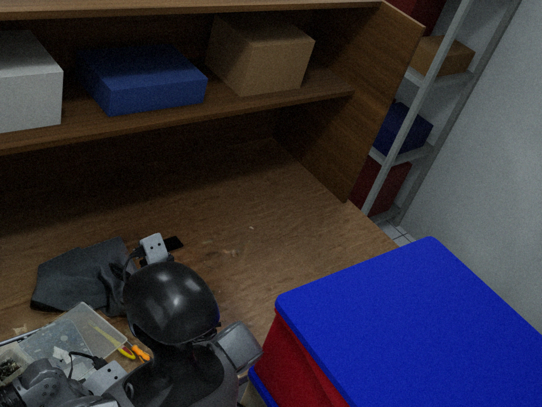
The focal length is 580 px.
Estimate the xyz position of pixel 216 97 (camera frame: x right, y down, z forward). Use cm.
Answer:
(-14.3, -27.8, 152.2)

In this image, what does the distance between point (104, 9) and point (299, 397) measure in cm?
82.3

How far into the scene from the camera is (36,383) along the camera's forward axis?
0.899 meters

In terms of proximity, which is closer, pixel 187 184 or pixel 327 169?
pixel 187 184

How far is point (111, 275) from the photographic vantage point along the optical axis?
136.3 cm

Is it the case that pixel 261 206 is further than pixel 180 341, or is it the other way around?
pixel 261 206

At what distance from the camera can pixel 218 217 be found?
1719 mm

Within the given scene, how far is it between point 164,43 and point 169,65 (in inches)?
6.41

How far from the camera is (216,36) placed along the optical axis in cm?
157.3

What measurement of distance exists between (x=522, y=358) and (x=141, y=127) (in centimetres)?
93.3

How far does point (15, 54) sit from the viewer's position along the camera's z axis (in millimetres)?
1172

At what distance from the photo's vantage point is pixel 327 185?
1974 mm

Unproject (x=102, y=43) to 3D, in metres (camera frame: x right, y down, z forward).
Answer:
(-0.420, -0.397, 1.449)

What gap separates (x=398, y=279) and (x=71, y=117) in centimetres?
78.4

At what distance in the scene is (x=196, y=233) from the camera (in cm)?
164.1

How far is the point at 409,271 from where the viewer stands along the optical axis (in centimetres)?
120.8

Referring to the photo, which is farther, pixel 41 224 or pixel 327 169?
pixel 327 169

